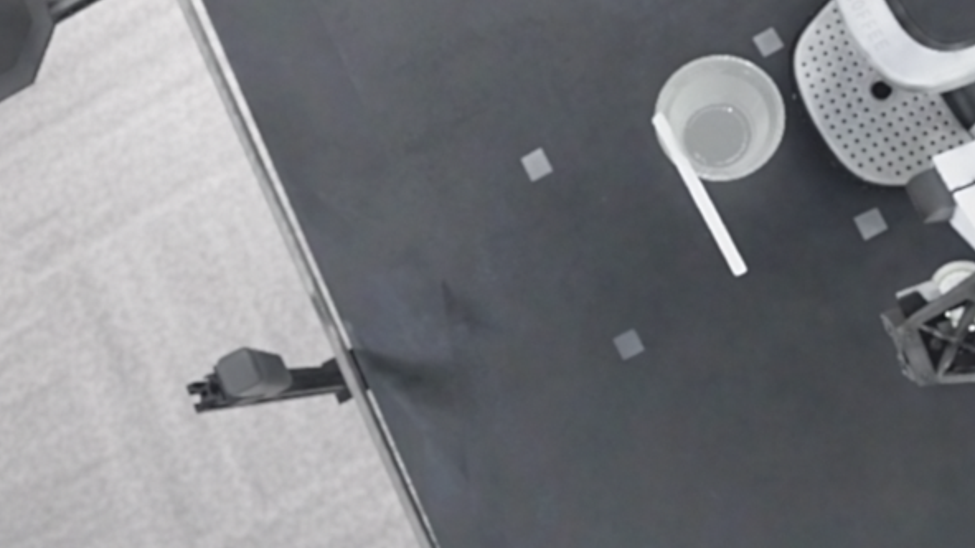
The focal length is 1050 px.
Estimate the clear cup located at column 739, row 106's real width, not how big it looks in the image. (in millimeters) Tell me briefly.
Answer:
Looks like 95 mm.
Quick one: depth of the clear cup located at column 739, row 106 in millimeters? Tell me briefly.
Answer:
Estimated at 857 mm.
distance from camera to the perforated tray located at column 873, row 113 in millimeters? Tell me briefly.
Answer:
About 815 mm.
